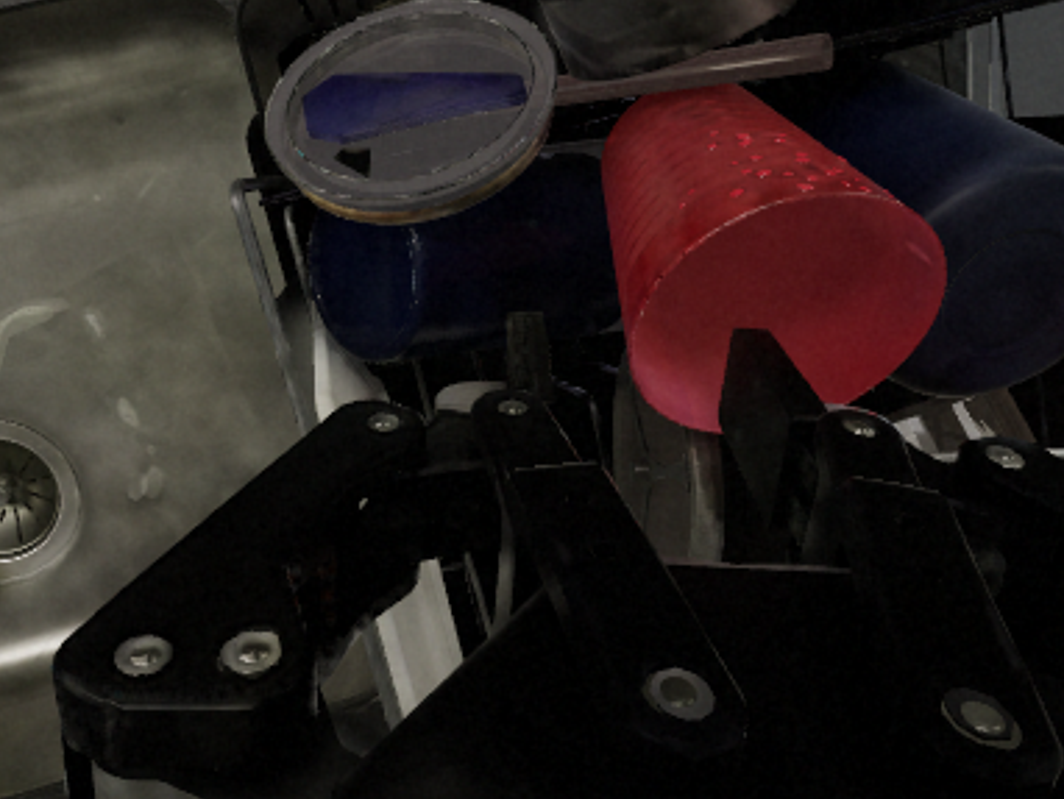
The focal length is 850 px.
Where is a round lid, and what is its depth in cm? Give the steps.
Pixel: (405, 148)
Edges: (276, 161), (556, 62)
Apparent size = sqrt((556 - 276)**2 + (161 - 62)**2) = 297 px
True size ~ 8.7 cm
Depth = focal length * true size / apparent size = 850 * 8.7 / 297 = 24.9 cm
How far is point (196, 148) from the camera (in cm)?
55.3
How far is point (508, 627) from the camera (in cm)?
9.0
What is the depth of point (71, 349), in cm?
56.7
